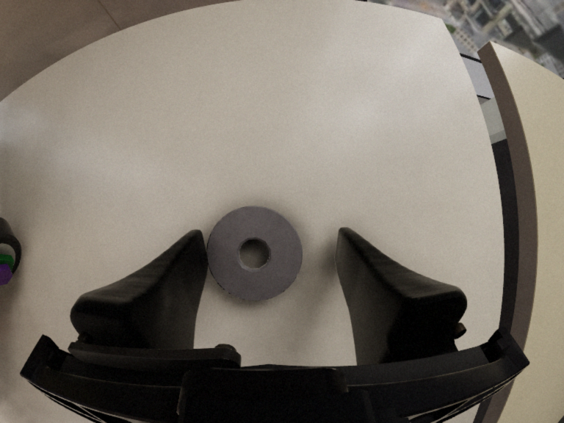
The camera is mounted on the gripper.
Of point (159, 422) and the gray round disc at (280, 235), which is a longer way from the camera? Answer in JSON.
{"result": "gray round disc at (280, 235)"}
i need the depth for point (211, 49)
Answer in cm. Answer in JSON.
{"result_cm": 13.1}
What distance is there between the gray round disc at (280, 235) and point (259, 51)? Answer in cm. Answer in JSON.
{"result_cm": 11.5}
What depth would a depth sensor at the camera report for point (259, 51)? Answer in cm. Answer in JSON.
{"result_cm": 13.2}
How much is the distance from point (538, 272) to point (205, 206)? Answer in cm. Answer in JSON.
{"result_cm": 28.8}
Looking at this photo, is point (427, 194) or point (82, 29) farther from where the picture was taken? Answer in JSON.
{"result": "point (82, 29)"}
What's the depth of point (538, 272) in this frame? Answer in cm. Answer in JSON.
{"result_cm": 13.3}
